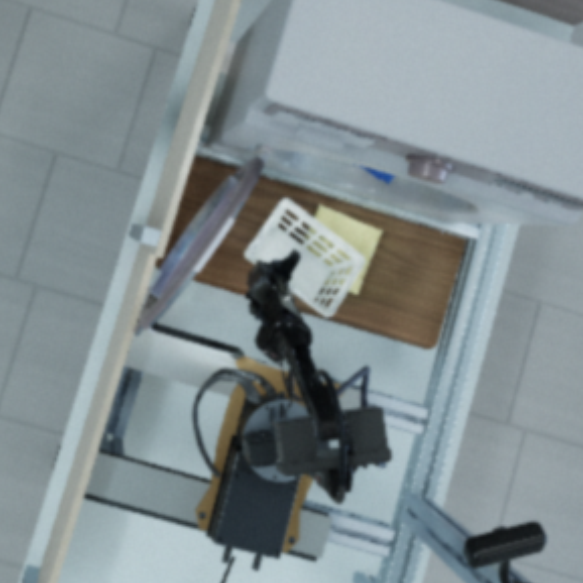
**dist the washing machine door at (228, 198) to the white basket at (275, 247)?**
1.0ft

**dist the point at (400, 113) to the point at (418, 428)?**
2.0ft

**dist the point at (462, 99) to the point at (581, 323)?**
5.4ft

**dist the point at (124, 196) to the point at (485, 529)?**
3.8ft

**How far back from the lens is the point at (418, 428)?**
4.6ft

**What's the difference between how far the point at (485, 529) is and how far the washing machine door at (228, 198) is from the camera?**
4.4ft

